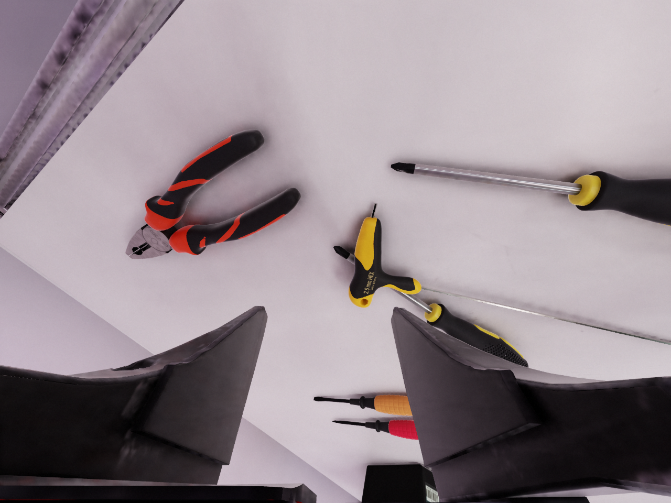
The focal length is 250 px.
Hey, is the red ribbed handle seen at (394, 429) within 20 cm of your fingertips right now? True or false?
False.

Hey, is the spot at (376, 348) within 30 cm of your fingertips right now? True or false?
True.

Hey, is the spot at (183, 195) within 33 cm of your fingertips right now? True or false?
True.

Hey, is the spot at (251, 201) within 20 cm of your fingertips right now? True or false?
True.

